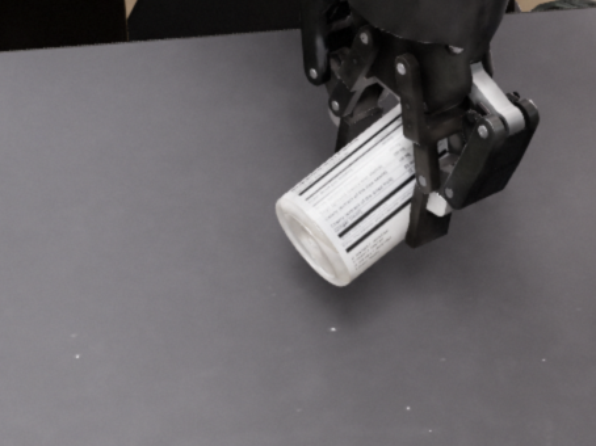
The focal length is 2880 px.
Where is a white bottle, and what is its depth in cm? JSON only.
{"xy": [370, 192], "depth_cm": 130.4}
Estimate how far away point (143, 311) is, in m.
1.364
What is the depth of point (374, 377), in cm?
133.3
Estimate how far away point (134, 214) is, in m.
1.409
